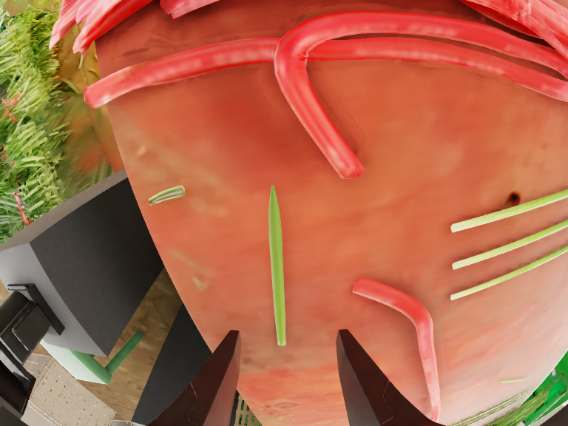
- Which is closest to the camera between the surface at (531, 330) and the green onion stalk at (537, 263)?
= green onion stalk at (537, 263)
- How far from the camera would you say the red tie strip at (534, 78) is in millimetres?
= 77
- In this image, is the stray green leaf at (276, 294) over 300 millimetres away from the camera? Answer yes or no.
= No
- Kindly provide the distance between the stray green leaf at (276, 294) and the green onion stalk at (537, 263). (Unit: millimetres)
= 194
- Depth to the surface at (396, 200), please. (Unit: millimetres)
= 116
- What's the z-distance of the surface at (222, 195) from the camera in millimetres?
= 118
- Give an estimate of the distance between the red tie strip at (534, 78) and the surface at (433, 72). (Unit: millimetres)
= 67
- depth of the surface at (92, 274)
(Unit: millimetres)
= 214
